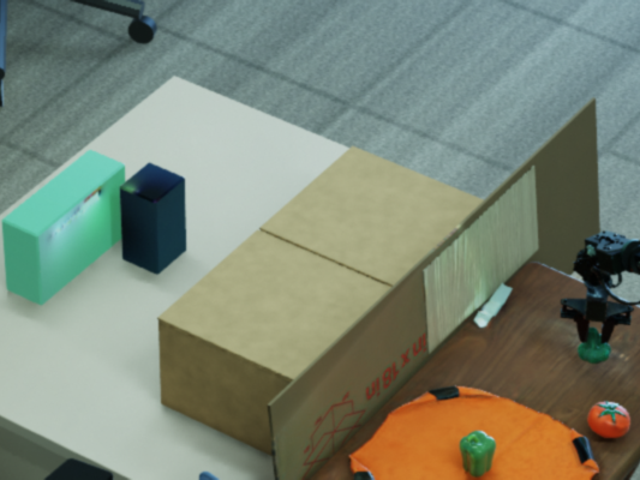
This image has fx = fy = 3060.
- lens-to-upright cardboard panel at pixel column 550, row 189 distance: 15 feet
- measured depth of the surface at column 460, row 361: 14 feet
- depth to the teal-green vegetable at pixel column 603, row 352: 14 feet
